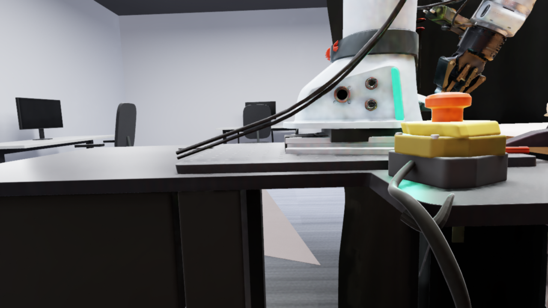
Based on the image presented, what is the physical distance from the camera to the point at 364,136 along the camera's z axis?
16.96 inches

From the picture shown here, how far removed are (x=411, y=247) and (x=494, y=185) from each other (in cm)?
113.5

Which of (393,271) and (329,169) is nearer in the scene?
(329,169)

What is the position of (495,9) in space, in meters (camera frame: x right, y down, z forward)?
(0.400, -0.261, 0.556)

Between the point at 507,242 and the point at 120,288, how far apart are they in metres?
1.49

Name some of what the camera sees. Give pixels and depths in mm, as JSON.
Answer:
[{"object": "stop button", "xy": [469, 164], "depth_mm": 277}]

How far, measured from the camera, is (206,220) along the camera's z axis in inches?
15.54

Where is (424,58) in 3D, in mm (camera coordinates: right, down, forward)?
(588, -372, 1205)

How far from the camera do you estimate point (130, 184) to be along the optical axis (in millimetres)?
386

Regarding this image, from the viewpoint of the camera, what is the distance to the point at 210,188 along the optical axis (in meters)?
0.39

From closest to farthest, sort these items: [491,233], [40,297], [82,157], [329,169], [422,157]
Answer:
[422,157] < [329,169] < [40,297] < [82,157] < [491,233]

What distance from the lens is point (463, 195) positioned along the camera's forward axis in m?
0.26

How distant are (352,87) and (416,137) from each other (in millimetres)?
169

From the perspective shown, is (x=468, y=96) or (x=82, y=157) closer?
(x=468, y=96)

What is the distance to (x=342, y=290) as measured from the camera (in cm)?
127.4

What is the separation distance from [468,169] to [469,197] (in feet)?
0.12

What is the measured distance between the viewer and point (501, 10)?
1.818 feet

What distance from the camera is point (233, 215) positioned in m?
0.39
